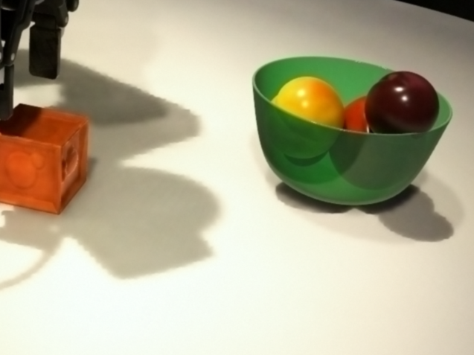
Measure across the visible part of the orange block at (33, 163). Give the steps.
Actual span ≈ 7.4 cm
Opposite edges: (25, 208), (45, 108)
Apparent span = √((45 − 25)² + (208 − 108)²) = 102 px
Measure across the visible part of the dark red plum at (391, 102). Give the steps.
Actual span ≈ 5.0 cm
Opposite edges: (364, 102), (438, 102)
Apparent span = 438 − 364 = 74 px
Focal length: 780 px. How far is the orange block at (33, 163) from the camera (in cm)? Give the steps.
Depth = focal length × actual span ÷ apparent span = 780 × 7.4 ÷ 102 = 56.6 cm
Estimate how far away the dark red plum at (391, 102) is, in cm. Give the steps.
Depth = focal length × actual span ÷ apparent span = 780 × 5.0 ÷ 74 = 52.7 cm
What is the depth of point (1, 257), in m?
0.485
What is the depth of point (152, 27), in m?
0.942
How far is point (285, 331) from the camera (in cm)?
45.5
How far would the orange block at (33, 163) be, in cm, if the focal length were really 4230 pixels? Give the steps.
Depth = focal length × actual span ÷ apparent span = 4230 × 7.4 ÷ 102 = 306.9 cm
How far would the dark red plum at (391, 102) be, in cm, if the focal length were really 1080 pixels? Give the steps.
Depth = focal length × actual span ÷ apparent span = 1080 × 5.0 ÷ 74 = 73.0 cm
